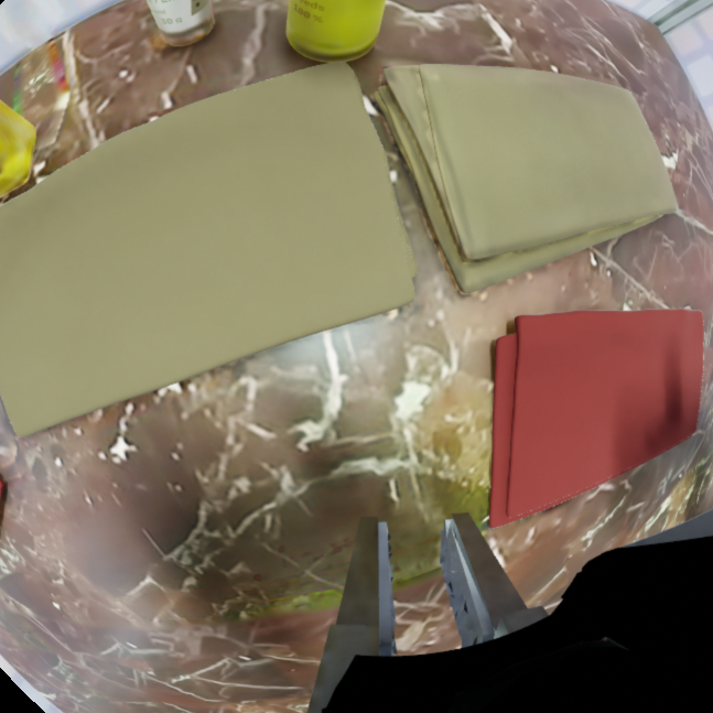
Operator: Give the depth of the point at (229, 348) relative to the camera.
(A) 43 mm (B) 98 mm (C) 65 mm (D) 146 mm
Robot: D
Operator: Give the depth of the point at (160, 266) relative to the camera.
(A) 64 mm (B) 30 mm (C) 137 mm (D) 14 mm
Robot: C
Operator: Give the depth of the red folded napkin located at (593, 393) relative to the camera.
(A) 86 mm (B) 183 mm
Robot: B
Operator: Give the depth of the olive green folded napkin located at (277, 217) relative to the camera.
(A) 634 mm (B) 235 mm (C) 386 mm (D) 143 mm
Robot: D
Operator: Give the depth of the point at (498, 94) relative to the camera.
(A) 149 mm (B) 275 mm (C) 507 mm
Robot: A
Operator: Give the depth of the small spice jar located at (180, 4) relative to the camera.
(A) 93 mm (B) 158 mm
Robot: A
